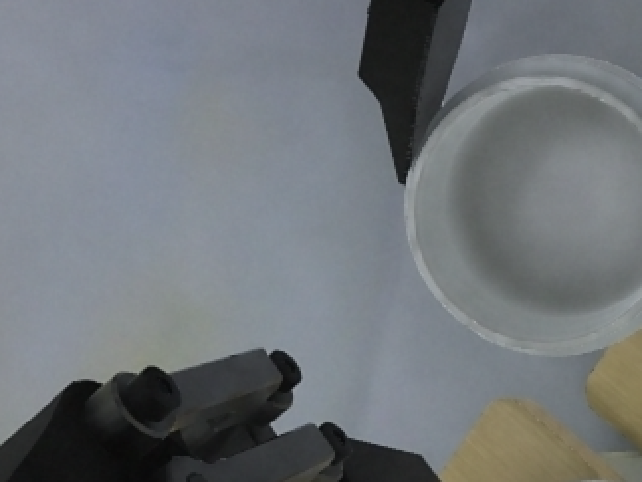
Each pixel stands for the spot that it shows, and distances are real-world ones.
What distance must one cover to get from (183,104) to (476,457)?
231 mm

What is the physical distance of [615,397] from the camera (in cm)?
42.5

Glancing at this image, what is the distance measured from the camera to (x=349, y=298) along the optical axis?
0.54m

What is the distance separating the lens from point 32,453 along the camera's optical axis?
187mm

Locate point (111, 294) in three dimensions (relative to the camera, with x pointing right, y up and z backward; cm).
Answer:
(-7.7, -2.0, -59.2)

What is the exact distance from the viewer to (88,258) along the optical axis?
600 mm

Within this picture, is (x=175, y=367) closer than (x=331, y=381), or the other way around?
(x=331, y=381)

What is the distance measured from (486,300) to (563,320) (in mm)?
17

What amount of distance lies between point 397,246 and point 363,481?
11.24 inches

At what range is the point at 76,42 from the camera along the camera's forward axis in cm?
61.3

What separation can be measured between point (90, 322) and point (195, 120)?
87 mm

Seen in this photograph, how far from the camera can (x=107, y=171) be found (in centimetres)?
59.8

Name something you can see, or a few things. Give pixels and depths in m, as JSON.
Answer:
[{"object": "white pot", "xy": [506, 223], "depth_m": 0.350}]

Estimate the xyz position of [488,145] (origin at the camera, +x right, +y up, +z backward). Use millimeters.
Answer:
(37, 21, -347)

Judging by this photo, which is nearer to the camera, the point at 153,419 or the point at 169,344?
the point at 153,419

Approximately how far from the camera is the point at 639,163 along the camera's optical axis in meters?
0.34

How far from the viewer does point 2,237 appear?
625 millimetres

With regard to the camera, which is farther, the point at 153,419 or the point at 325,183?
the point at 325,183
